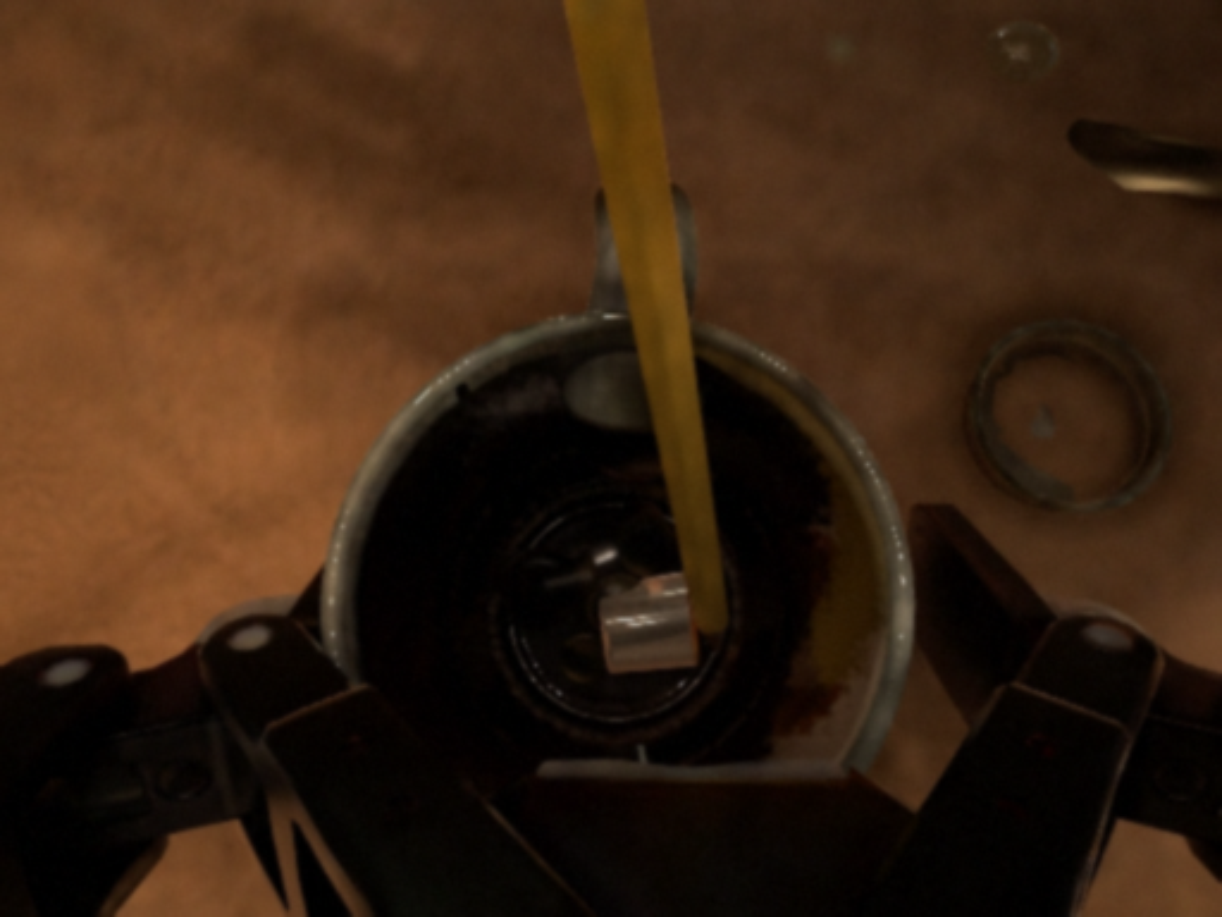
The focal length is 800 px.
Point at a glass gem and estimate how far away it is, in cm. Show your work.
Location: (1017, 56)
Opposite edges: (1021, 19), (1021, 85)
Size in the image = 85 − 19 = 66 px
Physical size ≈ 1.8 cm
Depth = focal length × physical size / size in the image = 800 × 1.8 / 66 = 21.8 cm
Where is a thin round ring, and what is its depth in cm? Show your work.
Location: (984, 447)
Opposite edges: (1066, 319), (1066, 510)
Size in the image = 510 − 319 = 191 px
Physical size ≈ 4.6 cm
Depth = focal length × physical size / size in the image = 800 × 4.6 / 191 = 19.3 cm
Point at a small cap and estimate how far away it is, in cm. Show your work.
Location: (645, 624)
Opposite edges: (642, 580), (655, 668)
Size in the image = √((655 − 642)² + (668 − 580)²) = 89 px
Physical size ≈ 1.8 cm
Depth = focal length × physical size / size in the image = 800 × 1.8 / 89 = 16.2 cm
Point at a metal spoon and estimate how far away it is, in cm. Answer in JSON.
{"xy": [1106, 149], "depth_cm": 20.4}
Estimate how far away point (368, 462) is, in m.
0.102
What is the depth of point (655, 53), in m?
0.214
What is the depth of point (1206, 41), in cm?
21.3
